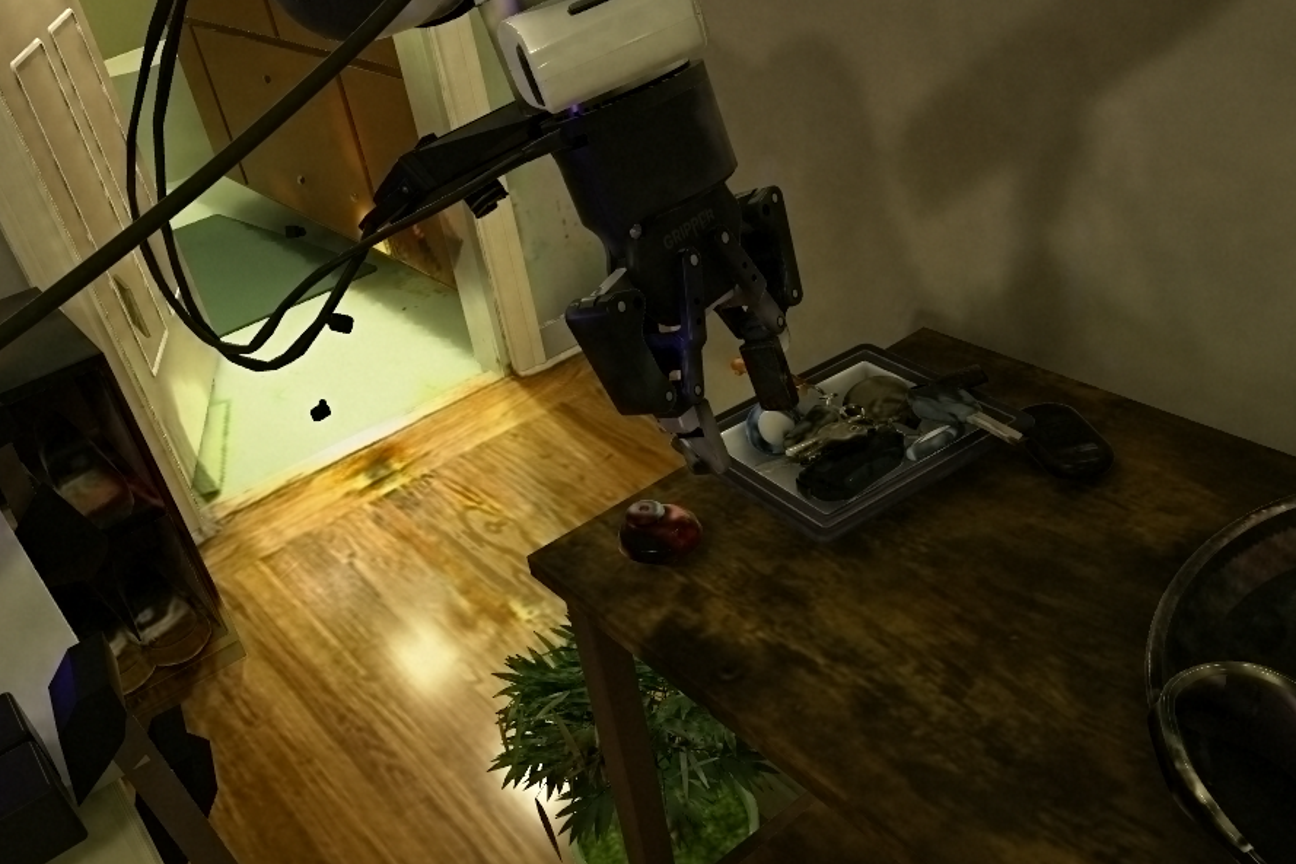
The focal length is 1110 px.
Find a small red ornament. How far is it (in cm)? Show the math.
Position in the image: (646, 519)
Edges: (621, 526), (699, 542)
Size in the image = √((699 - 621)² + (542 - 526)²) = 80 px
Real size ≈ 4.5 cm
Distance = focal length · real size / size in the image = 1110 · 4.5 / 80 = 62.4 cm
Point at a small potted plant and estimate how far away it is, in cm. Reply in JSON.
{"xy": [567, 700], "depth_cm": 100.9}
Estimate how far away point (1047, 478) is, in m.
0.636
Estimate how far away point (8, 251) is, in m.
1.753
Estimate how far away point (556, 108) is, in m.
0.403
